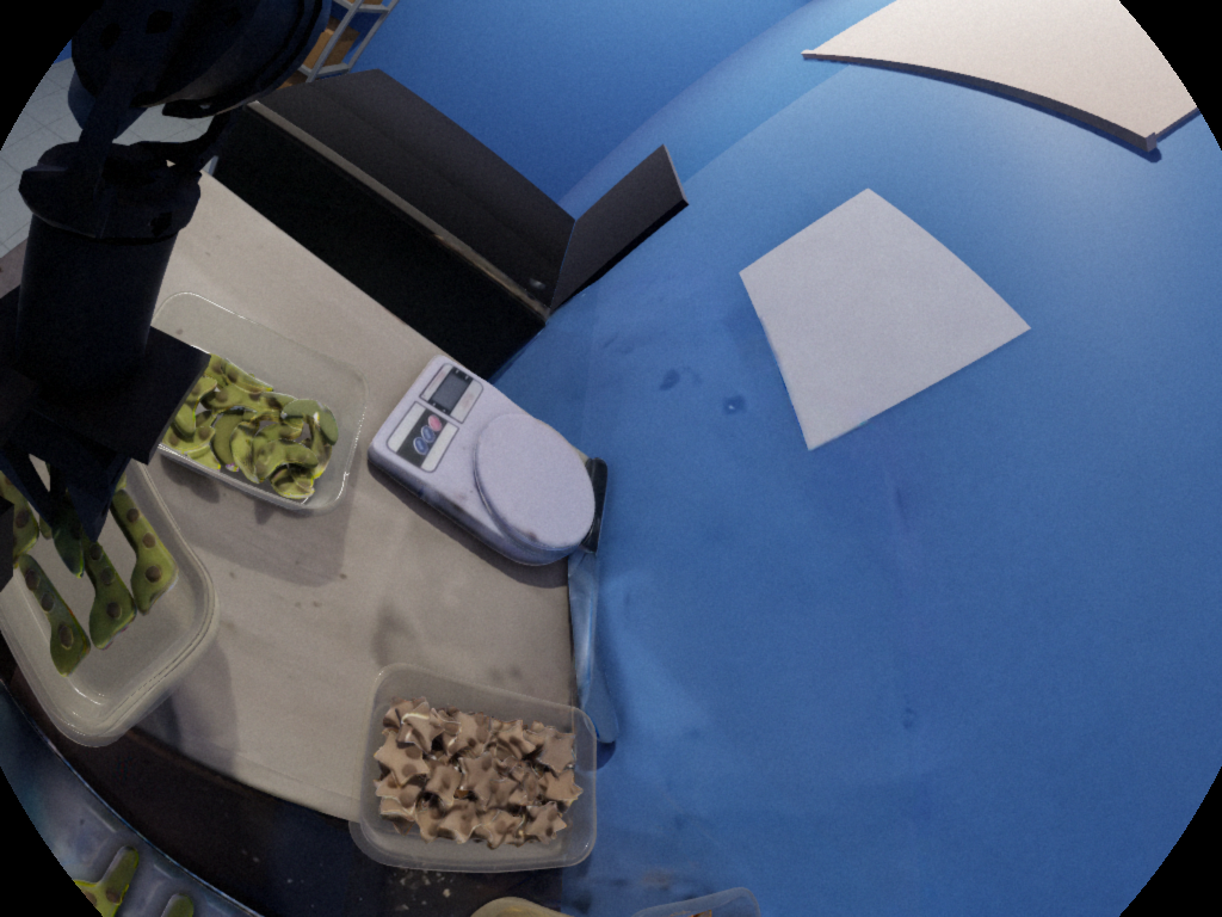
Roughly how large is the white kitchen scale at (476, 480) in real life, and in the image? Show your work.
Actual size ≈ 22.0 cm
Opposite edges: (399, 402), (587, 533)
Size in the image = √((587 − 399)² + (533 − 402)²) = 229 px
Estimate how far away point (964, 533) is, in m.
0.236
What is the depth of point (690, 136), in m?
1.202
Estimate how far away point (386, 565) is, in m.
0.328
